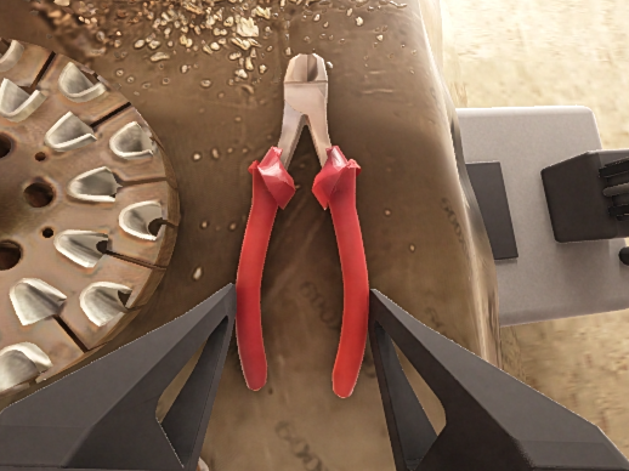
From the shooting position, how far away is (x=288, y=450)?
121mm

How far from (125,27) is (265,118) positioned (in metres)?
0.103

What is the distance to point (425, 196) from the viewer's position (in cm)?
14.6

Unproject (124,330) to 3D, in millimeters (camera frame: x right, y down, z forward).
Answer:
(-102, 51, 117)

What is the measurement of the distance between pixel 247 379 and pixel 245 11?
0.731 ft

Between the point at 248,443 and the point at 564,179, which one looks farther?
the point at 564,179

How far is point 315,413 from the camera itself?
12.5 centimetres

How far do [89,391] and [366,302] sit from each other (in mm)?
97

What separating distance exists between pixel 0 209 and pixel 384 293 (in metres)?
0.167

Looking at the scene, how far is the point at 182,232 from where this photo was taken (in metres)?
0.129

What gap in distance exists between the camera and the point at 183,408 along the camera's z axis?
0.262 ft

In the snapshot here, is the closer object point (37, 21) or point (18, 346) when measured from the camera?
point (18, 346)

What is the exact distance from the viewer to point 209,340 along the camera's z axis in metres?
0.095

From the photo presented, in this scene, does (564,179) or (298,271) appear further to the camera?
(564,179)

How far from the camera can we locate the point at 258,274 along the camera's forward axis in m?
0.117

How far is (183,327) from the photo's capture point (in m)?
0.068

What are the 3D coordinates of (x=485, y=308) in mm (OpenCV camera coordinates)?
(151, 67, 218)

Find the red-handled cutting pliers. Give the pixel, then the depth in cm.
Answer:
[272, 182], 10.7 cm
